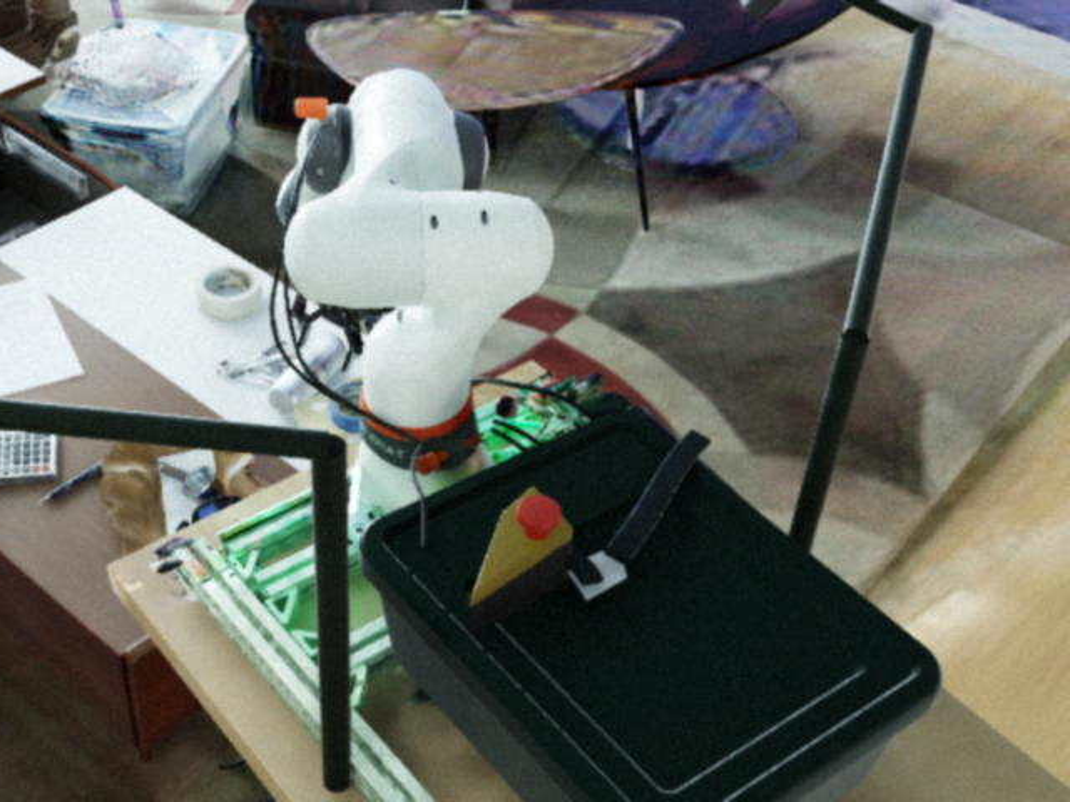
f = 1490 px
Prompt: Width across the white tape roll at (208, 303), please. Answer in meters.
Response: ~0.11 meters.

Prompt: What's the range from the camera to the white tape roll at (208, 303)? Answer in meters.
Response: ~2.42 meters.

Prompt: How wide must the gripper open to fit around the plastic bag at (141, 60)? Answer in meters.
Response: ~0.26 meters.

